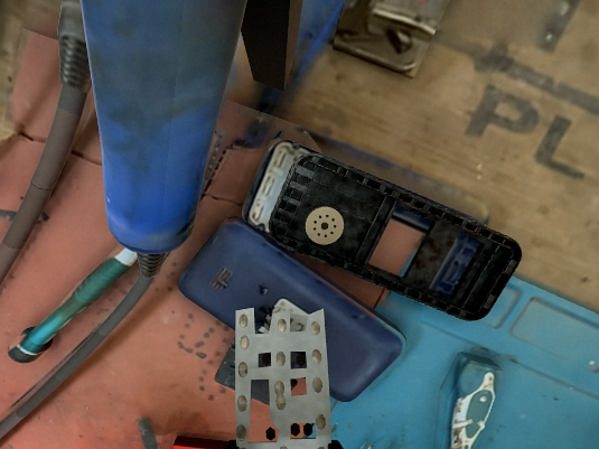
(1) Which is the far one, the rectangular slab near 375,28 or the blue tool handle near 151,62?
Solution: rectangular slab
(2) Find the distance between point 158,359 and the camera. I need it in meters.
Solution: 0.141
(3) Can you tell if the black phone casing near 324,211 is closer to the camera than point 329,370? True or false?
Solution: True
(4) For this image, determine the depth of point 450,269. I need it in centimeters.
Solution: 13.7
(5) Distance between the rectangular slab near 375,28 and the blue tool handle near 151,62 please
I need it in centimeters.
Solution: 11.0
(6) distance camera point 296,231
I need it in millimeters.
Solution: 124
